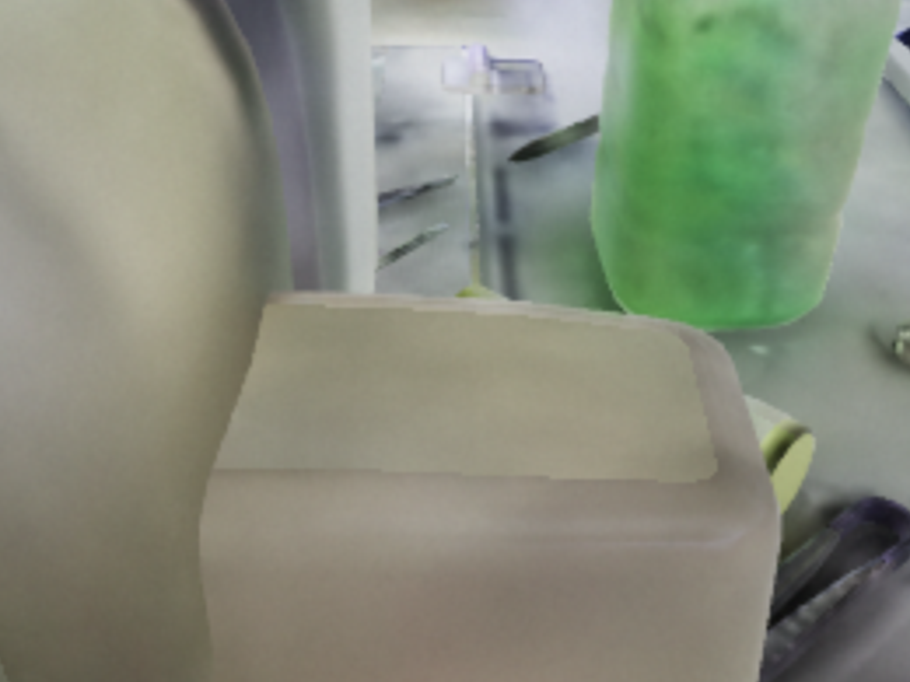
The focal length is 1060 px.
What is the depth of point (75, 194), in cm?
7.8
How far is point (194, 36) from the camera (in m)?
0.107
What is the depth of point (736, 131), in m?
0.337
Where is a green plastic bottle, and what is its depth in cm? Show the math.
Location: (722, 96)
Endpoints: (609, 46), (881, 76)
Span in pixels = √((881 − 609)² + (76 − 46)²) = 274 px
Physical span ≈ 9.1 cm
Distance from the camera = focal length × physical span ÷ span in pixels = 1060 × 9.1 ÷ 274 = 35.2 cm
